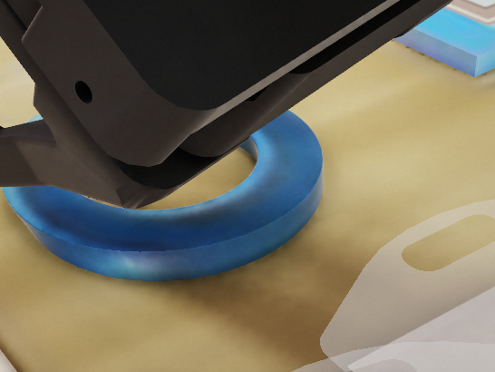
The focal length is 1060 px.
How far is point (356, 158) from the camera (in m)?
0.242
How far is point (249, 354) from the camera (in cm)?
19.1
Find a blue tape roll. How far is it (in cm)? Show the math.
Pixel: (225, 245)
Edge pixels: (45, 247), (323, 172)
Apparent span = √((323 - 45)² + (247 - 172)²) = 288 px
Actual span ≈ 6.0 cm
Distance = focal length · actual span / apparent span = 1060 · 6.0 / 288 = 22.1 cm
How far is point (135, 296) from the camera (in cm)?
20.6
